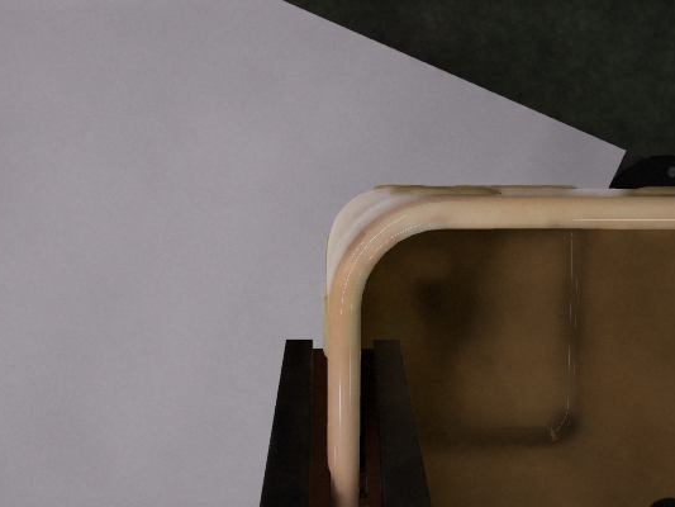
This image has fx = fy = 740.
**If I'm looking through this camera, how far away is the point at column 105, row 306?**
Depth: 0.575 metres.

**Estimate how far from the lens the point at column 631, row 397 is.**
I'd estimate 0.182 metres.

**What's the range from the camera to the point at column 188, row 171?**
I'd say 0.563 metres.

**At what distance from the camera does the point at column 107, row 283 appear?**
Roughly 0.572 metres from the viewpoint.

**Need the closer of the point at column 399, row 302 and the point at column 271, row 115 to the camera.**
Pretty sure it's the point at column 399, row 302.

**Give me the range from the camera to the point at column 29, row 134.**
Its depth is about 0.559 metres.

